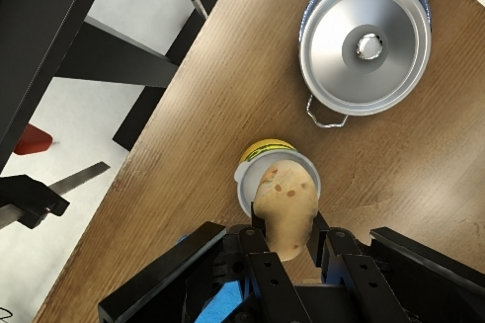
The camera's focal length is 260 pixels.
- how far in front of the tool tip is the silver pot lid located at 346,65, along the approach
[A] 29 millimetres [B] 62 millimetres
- [B] 62 millimetres
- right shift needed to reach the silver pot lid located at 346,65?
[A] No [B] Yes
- [B] Yes
